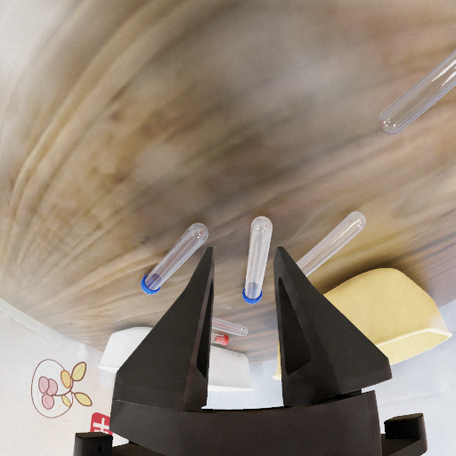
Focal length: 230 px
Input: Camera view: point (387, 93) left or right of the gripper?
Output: right
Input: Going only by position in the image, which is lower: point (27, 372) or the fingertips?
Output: point (27, 372)
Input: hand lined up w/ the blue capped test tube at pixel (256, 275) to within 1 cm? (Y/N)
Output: N
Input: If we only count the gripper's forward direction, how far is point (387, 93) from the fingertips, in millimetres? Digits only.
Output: 15
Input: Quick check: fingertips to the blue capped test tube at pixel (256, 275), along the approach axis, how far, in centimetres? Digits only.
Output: 0.5
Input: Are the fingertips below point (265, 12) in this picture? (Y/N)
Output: Y
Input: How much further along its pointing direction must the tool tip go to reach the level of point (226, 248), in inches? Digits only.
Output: 0.7
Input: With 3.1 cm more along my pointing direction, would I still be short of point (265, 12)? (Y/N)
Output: N
